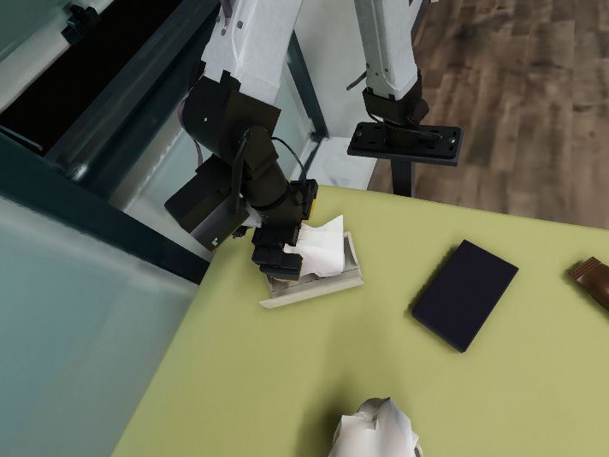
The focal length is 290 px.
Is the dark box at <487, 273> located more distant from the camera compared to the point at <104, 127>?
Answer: Nope
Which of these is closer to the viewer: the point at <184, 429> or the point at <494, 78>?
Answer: point at <184, 429>
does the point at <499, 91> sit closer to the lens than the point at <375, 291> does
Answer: Nope
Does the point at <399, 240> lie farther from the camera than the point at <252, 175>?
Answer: Yep
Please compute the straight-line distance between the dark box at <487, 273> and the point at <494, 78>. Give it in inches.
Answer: 62.5
